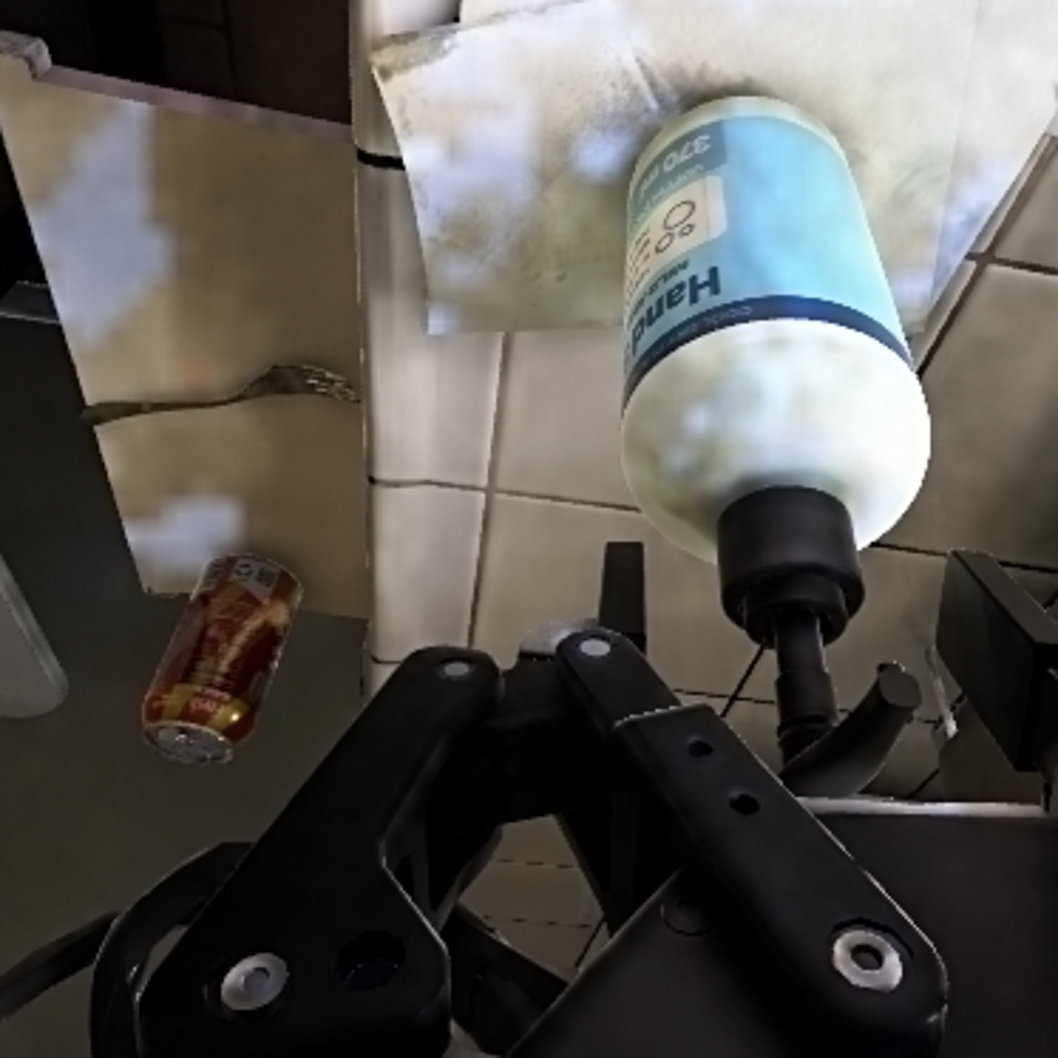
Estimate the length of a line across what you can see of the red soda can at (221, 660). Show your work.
Real span ≈ 6.4 cm
Endpoints: (170, 642), (272, 678)
Span in pixels = √((272 - 170)² + (678 - 642)²) = 108 px
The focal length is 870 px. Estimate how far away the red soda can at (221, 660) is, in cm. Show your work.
Depth = focal length × real span / span in pixels = 870 × 6.4 / 108 = 51.6 cm
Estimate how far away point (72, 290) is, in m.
0.440
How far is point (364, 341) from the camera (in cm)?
31.8
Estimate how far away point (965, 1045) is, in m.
0.068
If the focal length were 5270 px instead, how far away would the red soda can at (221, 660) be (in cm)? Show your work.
Depth = focal length × real span / span in pixels = 5270 × 6.4 / 108 = 312.3 cm
